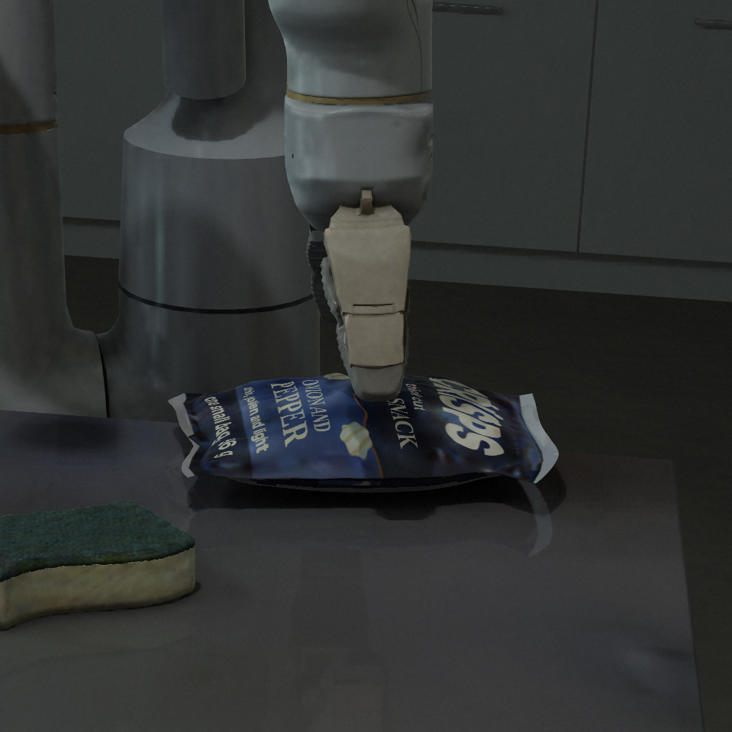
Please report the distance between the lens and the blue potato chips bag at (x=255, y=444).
129 cm
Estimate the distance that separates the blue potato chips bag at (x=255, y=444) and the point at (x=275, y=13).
23 cm
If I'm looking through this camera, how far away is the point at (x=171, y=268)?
158 cm
